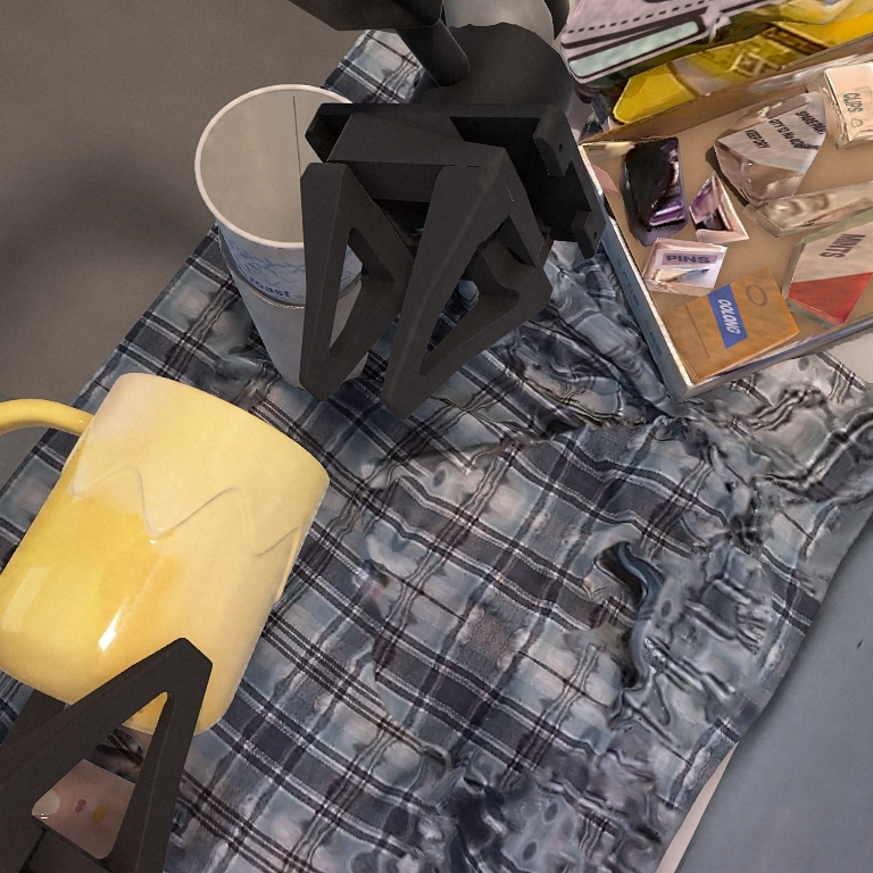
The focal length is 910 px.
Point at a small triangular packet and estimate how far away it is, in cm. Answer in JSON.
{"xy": [718, 222], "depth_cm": 63.6}
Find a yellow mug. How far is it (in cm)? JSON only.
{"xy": [164, 477], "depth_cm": 27.5}
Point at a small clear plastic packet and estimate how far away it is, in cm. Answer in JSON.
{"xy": [758, 139], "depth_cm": 62.5}
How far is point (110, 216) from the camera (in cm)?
147.5
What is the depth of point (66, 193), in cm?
148.1
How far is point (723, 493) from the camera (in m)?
0.594
